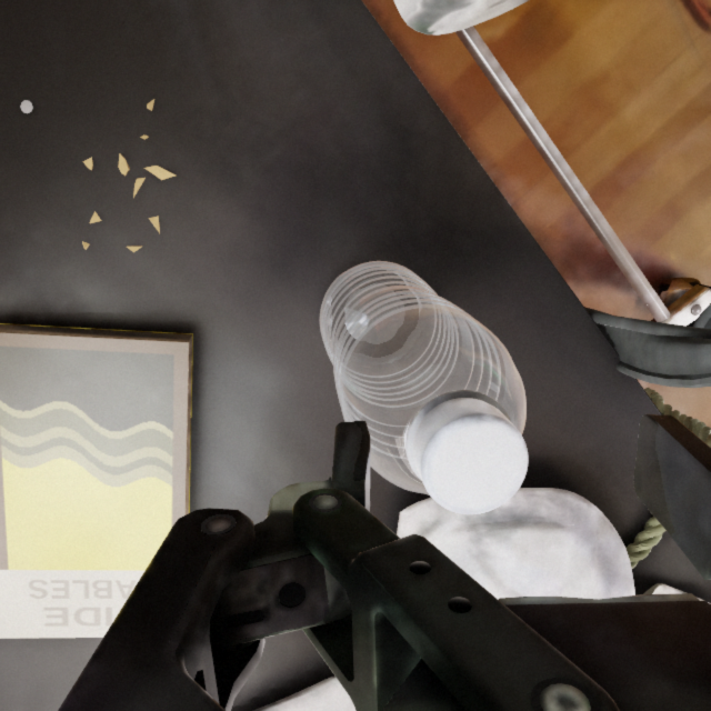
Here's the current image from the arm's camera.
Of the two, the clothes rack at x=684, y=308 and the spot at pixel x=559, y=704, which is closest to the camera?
The spot at pixel x=559, y=704, by the look of it.
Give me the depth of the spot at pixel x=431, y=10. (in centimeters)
Around 12.0cm.
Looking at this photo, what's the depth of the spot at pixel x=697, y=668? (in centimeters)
Its depth is about 8.3cm.
